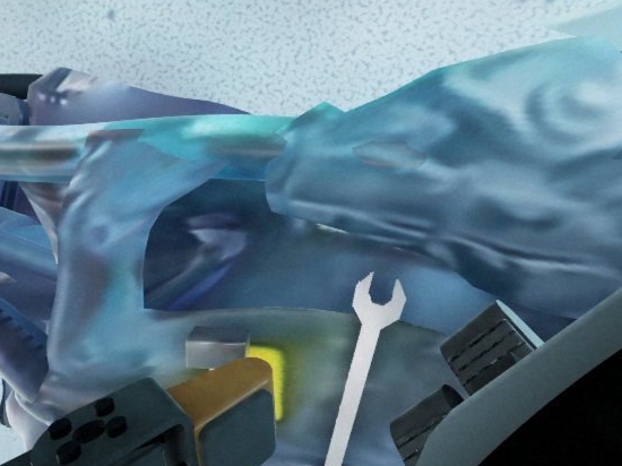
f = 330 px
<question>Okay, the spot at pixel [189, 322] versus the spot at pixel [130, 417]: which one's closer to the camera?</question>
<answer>spot at pixel [130, 417]</answer>
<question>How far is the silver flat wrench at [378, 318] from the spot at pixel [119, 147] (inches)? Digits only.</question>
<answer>4.8</answer>
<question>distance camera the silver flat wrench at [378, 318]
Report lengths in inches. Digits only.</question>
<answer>4.8</answer>
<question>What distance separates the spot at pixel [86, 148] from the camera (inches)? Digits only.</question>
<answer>5.3</answer>
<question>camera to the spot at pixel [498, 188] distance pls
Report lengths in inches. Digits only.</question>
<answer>4.3</answer>
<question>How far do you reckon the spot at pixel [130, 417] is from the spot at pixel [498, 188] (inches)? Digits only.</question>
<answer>4.8</answer>
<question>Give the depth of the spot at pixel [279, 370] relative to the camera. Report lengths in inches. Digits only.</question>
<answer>5.5</answer>
